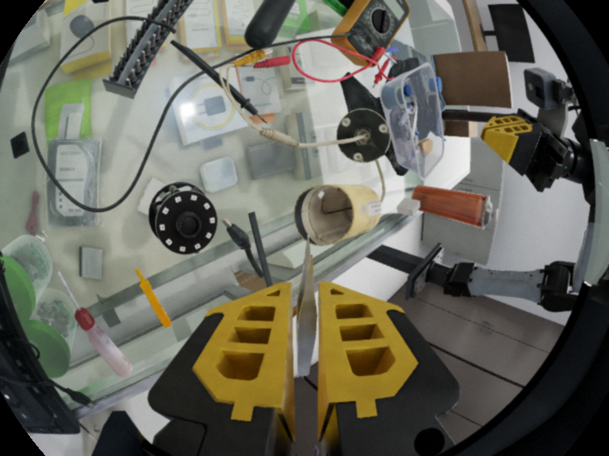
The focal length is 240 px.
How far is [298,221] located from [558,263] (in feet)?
1.801

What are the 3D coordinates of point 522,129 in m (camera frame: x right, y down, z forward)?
(0.235, -0.107, 0.164)

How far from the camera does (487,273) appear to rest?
44.5 cm

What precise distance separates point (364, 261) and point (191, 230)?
1821 mm

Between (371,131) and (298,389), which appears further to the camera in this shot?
(298,389)

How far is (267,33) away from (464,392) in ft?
6.900

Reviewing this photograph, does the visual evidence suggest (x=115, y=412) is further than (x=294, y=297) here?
No

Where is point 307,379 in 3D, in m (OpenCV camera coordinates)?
(0.022, 1.222, 1.649)

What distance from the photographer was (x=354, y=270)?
181.2cm

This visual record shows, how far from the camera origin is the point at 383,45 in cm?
24.3

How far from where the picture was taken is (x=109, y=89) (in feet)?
0.388

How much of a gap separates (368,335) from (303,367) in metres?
0.063

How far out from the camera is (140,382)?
0.616 feet

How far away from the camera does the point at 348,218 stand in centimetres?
32.6

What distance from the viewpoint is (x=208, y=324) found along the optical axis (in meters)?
0.060

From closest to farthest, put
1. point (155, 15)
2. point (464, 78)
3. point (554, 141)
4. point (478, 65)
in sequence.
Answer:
point (155, 15)
point (554, 141)
point (478, 65)
point (464, 78)

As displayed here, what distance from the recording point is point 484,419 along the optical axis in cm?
90.7
